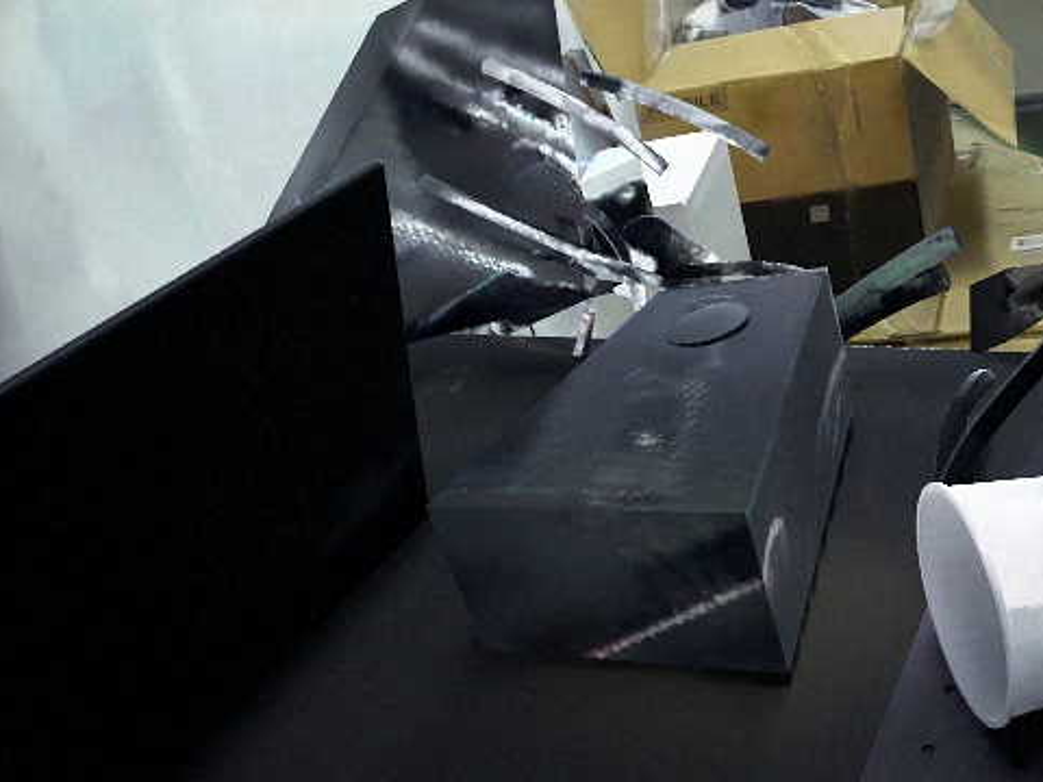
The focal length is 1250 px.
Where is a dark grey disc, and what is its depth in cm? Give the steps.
Pixel: (713, 326)
Edge pixels: (667, 339), (749, 312)
Size in the image = √((749 - 667)² + (339 - 312)²) = 86 px
Physical size ≈ 3.9 cm
Distance = focal length × physical size / size in the image = 1250 × 3.9 / 86 = 56.7 cm
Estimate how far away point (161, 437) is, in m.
0.448
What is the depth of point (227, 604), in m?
0.505
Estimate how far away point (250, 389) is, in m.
0.486
